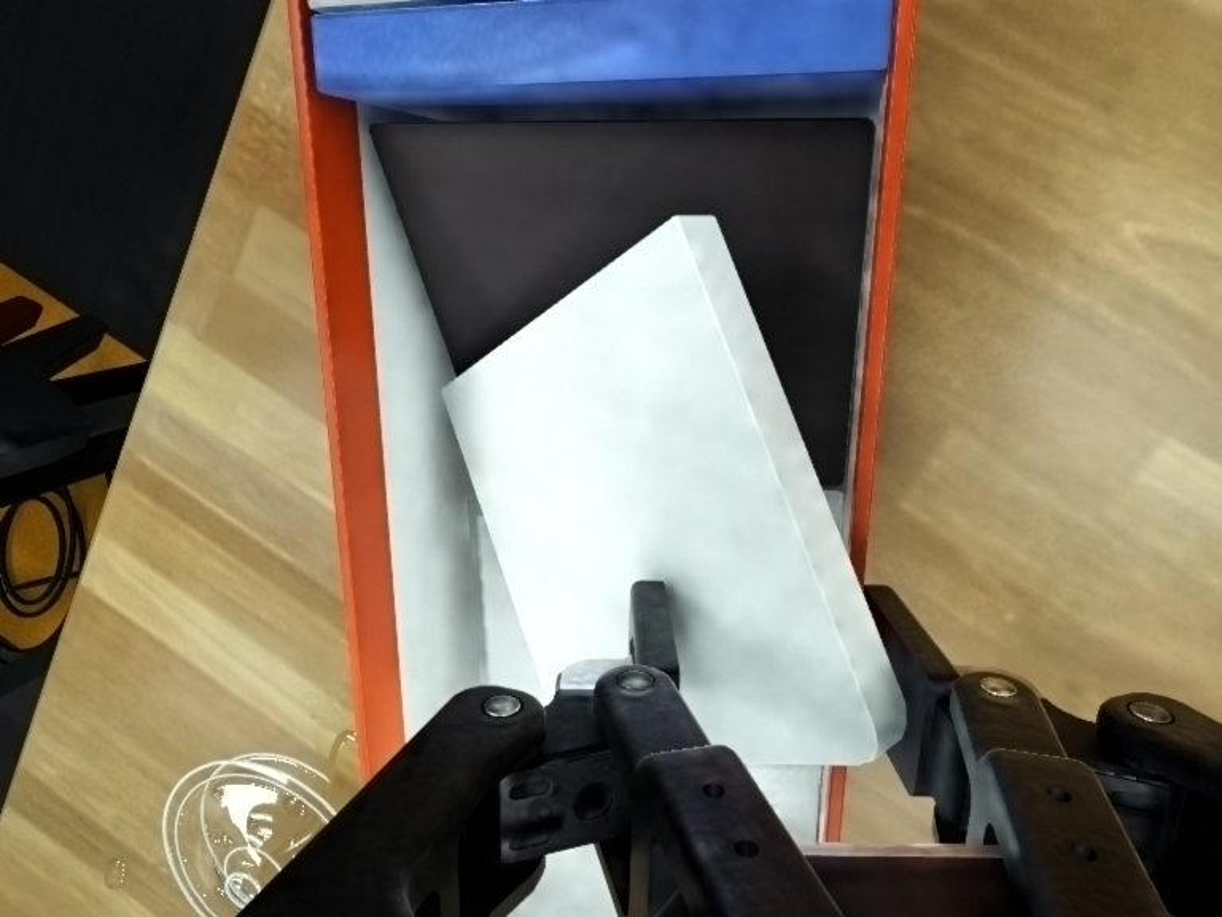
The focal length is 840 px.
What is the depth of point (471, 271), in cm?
19.2
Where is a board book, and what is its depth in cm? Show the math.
Location: (627, 483)
Endpoints: (567, 296), (750, 763)
Span in the image = √((750 − 567)² + (763 − 296)²) = 502 px
Real span ≈ 9.5 cm
Depth = focal length × real span ÷ span in the image = 840 × 9.5 ÷ 502 = 15.9 cm
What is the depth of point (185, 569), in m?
0.315
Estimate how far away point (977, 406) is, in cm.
22.5
